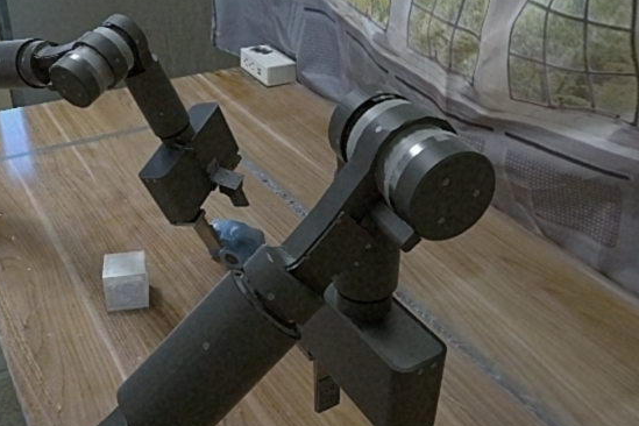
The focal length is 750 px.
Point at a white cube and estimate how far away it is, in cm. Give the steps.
Position in the image: (129, 276)
Edges: (122, 252), (128, 309)
Span in the image = sqrt((128 - 122)**2 + (309 - 252)**2) = 57 px
Physical span ~ 7.3 cm
Depth = focal length * physical span / span in the image = 750 * 7.3 / 57 = 96.1 cm
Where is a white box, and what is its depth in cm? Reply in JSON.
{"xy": [264, 61], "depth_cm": 162.0}
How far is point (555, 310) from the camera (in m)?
0.948
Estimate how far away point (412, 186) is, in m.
0.397
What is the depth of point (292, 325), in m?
0.451
